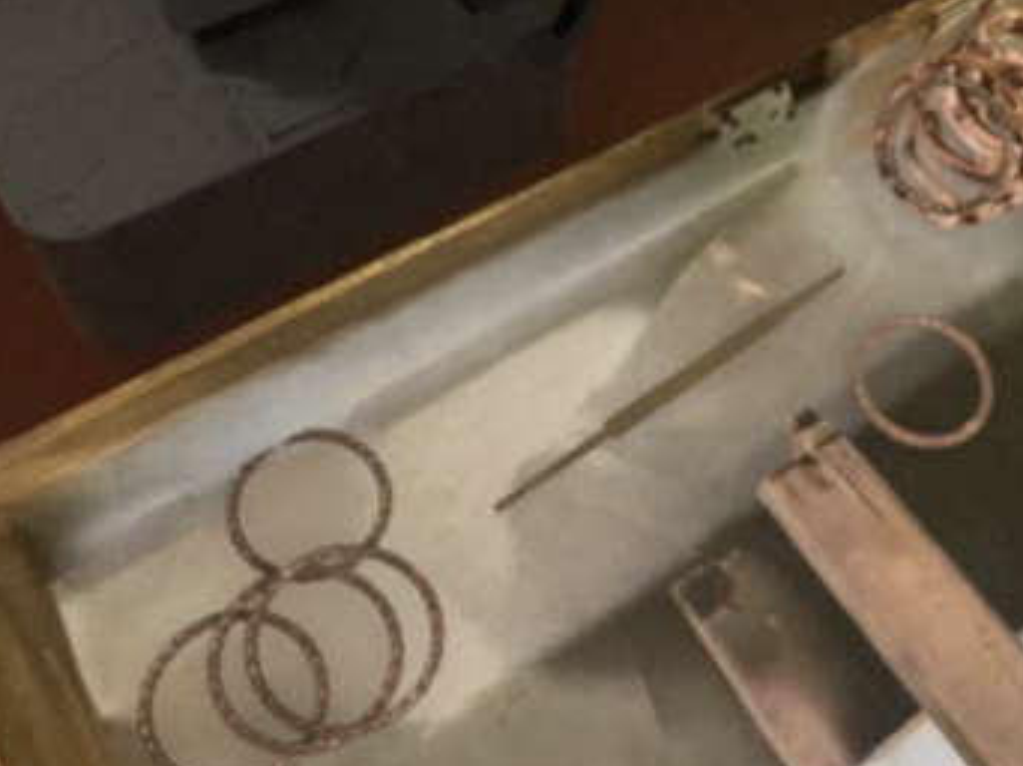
farther item, the olive-brown file near [776, 315] vs the wooden bench block near [877, 575]	the olive-brown file
the twisted ring near [435, 608] aperture needed	6.2 cm
the twisted ring near [435, 608] depth (from camera)	41.7 cm
